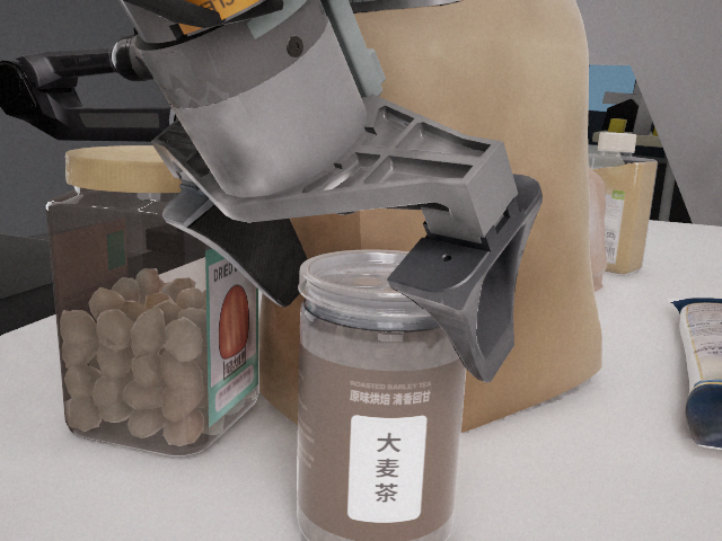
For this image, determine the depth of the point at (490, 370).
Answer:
24.7 cm.
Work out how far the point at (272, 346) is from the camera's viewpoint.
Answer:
40.6 cm.
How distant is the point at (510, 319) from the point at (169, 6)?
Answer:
15.3 cm.
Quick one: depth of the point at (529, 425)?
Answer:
41.4 cm.
